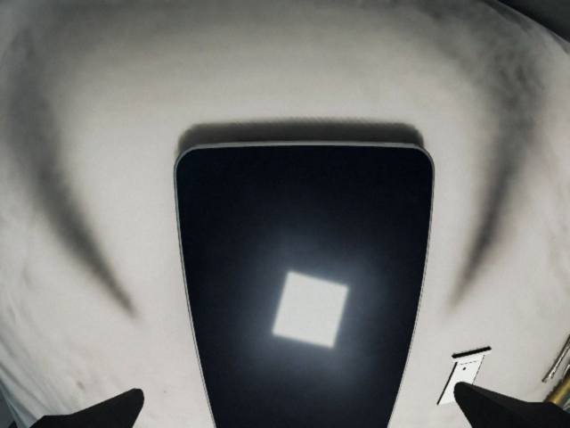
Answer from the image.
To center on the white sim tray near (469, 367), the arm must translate right.
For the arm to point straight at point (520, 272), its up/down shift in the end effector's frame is 3.4 centimeters up.
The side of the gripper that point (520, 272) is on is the right.
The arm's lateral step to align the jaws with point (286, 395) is 0.5 centimeters to the left.
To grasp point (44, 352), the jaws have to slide left.
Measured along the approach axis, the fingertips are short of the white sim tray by 1.5 centimeters.
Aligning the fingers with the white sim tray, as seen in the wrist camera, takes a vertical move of 1.2 centimeters down.
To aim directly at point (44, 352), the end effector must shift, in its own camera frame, down.
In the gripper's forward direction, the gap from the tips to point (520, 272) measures 0.7 centimeters.
